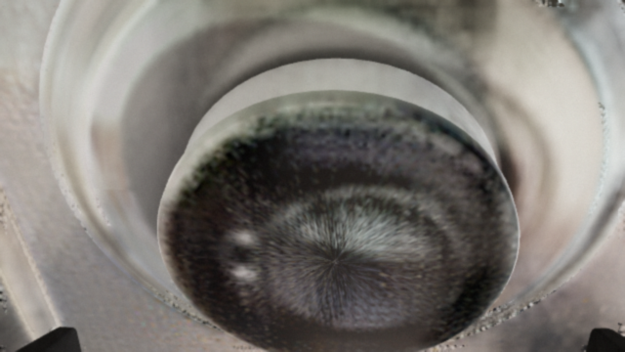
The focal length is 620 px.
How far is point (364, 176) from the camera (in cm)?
11.3
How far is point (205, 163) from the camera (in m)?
0.115
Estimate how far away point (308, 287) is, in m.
0.132
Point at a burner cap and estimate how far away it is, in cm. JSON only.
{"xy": [334, 262], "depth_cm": 12.7}
